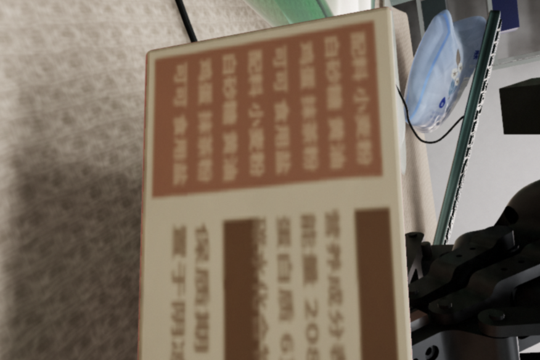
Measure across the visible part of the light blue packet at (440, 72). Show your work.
Physical size ~ 18.2 cm
Endpoints: (417, 131), (461, 19)
Size in the image = sqrt((461 - 417)**2 + (131 - 19)**2) = 120 px
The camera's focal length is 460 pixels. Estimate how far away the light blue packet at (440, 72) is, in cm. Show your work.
Distance = focal length * physical size / size in the image = 460 * 18.2 / 120 = 69.8 cm
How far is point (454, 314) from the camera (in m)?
0.17
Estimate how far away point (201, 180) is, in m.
0.09
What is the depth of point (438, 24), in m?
0.67
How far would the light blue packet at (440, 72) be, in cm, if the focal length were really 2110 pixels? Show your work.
Distance = focal length * physical size / size in the image = 2110 * 18.2 / 120 = 320.0 cm
